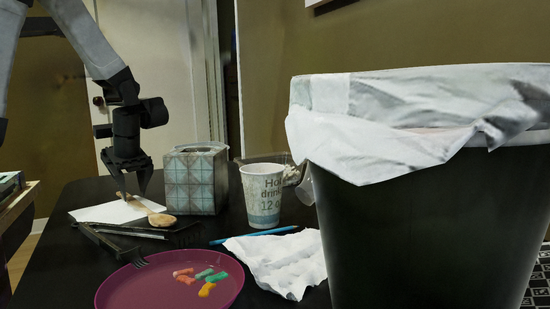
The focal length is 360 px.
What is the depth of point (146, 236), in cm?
63.8
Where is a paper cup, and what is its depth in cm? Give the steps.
Pixel: (265, 196)
Opposite edges: (262, 162), (262, 229)
Apparent size = 229 − 162 = 67 px
Physical size ≈ 13.5 cm
Depth = focal length × physical size / apparent size = 360 × 13.5 / 67 = 72.5 cm
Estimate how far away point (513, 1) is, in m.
0.615
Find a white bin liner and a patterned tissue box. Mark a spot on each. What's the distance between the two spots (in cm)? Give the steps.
White bin liner: pixel (436, 113), depth ≈ 22.7 cm
Patterned tissue box: pixel (186, 181), depth ≈ 74.6 cm
Offset across the image ≈ 29.9 cm
Depth offset = 74.6 − 22.7 = 51.9 cm
Total distance = √(offset across the image² + depth offset²) = √(29.9² + 51.9²) = 59.9 cm
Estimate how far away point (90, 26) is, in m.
0.690
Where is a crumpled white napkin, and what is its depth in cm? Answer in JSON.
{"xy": [292, 274], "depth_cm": 50.5}
